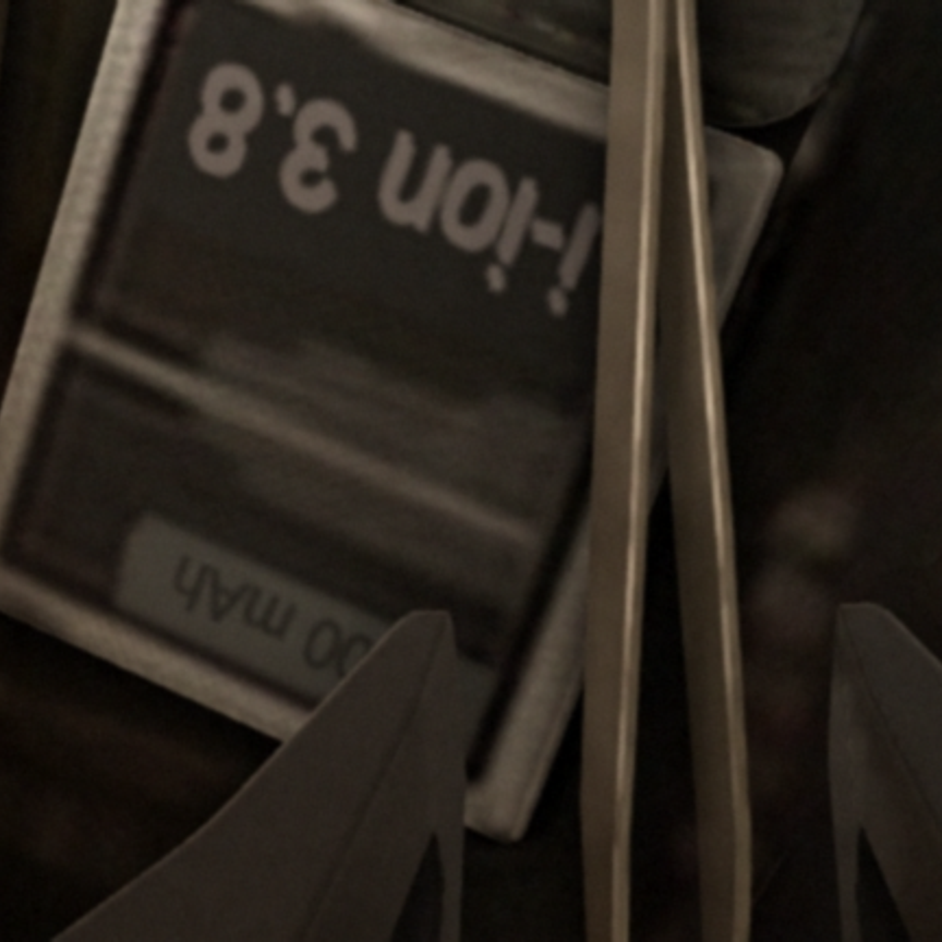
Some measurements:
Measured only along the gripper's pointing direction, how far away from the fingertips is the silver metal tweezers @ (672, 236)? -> approximately 2.4 centimetres
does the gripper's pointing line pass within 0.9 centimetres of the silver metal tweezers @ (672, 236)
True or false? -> false
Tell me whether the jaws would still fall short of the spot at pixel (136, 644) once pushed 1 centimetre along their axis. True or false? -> true
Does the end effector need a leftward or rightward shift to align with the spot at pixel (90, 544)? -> left
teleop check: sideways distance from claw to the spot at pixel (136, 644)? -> left: 4.3 centimetres
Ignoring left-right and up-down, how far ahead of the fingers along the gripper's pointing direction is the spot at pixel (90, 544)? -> approximately 2.8 centimetres
